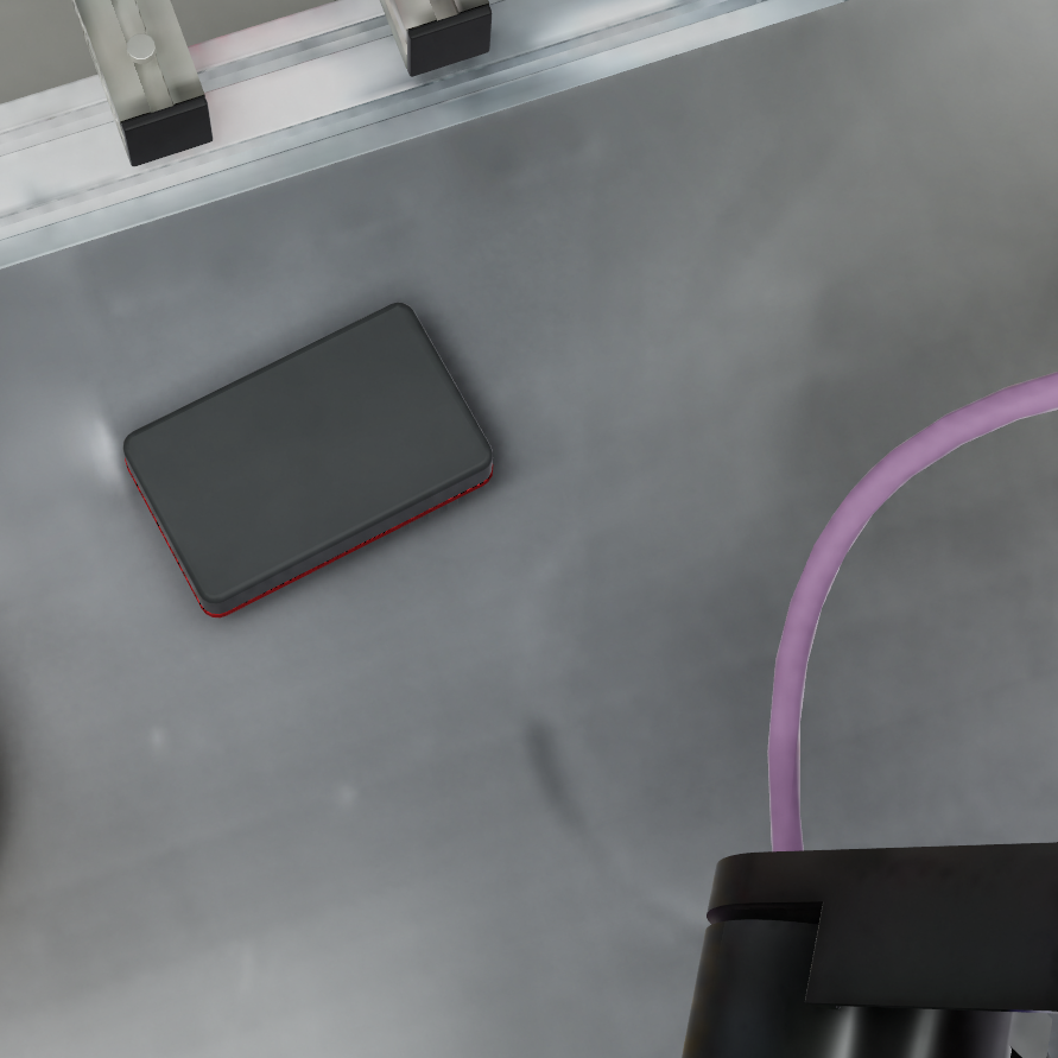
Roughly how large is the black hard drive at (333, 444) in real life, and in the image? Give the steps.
Actual span: about 10.9 cm
Edge pixels: (161, 532), (455, 383)
Apparent span = sqrt((455 - 161)^2 + (532 - 383)^2) = 330 px
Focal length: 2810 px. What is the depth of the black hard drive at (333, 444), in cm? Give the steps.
Distance from the camera = focal length * actual span / apparent span = 2810 * 10.9 / 330 = 92.8 cm
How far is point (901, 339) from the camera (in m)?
0.959
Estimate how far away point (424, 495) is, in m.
0.919
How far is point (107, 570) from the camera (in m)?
0.932
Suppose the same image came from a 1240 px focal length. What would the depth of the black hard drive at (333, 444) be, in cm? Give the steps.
Distance from the camera = focal length * actual span / apparent span = 1240 * 10.9 / 330 = 41.0 cm
